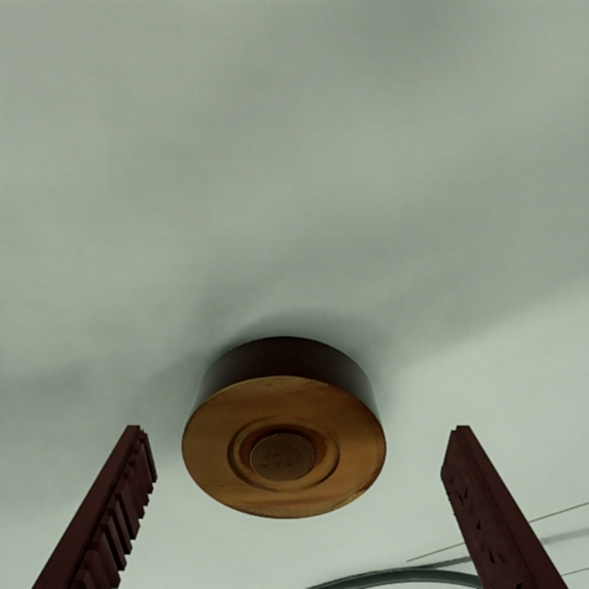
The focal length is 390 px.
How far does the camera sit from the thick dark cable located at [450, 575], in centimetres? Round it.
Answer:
23 centimetres.
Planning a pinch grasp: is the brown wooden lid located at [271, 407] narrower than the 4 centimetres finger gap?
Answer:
No
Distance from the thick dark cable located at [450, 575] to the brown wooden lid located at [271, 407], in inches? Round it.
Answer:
About 7 inches apart.
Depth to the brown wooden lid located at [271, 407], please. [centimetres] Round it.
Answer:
It's 14 centimetres away.
